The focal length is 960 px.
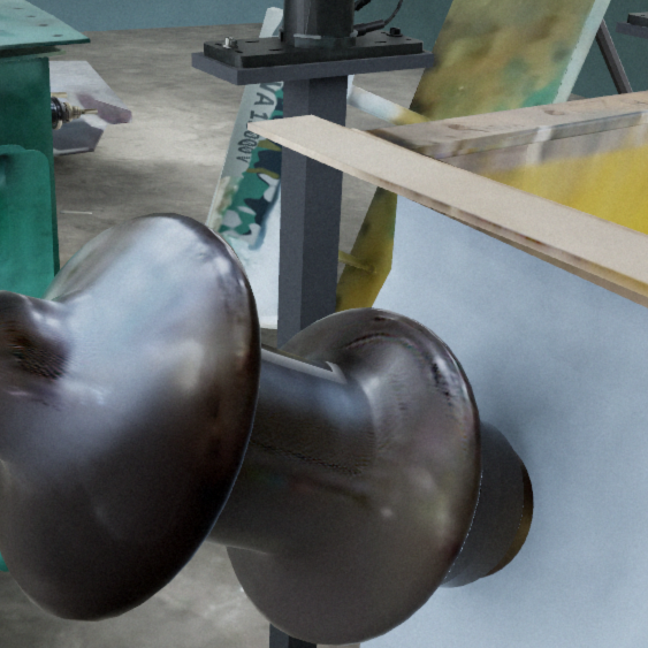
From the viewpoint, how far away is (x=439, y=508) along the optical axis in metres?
0.330

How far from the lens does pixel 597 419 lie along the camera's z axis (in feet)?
1.327

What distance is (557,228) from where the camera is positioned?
0.371m

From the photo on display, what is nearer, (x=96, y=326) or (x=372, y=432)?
(x=96, y=326)

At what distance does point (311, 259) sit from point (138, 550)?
26.74 inches

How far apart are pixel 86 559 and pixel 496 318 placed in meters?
0.243

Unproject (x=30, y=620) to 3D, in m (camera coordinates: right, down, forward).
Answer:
(-0.460, 0.465, 1.513)

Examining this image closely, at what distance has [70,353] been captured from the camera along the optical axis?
0.275 m

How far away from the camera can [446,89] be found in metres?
1.903

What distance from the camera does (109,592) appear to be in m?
0.271

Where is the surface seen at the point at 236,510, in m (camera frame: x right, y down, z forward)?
(-0.028, 0.060, 0.310)

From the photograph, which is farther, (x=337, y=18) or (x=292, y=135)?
(x=337, y=18)

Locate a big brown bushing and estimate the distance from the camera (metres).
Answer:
(188, 408), 0.263 metres

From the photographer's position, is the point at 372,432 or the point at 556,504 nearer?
the point at 372,432

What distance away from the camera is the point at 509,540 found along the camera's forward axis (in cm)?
39.7

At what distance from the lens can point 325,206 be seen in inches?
36.01

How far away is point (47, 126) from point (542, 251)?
42.31 inches

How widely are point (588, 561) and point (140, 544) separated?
20.6 centimetres
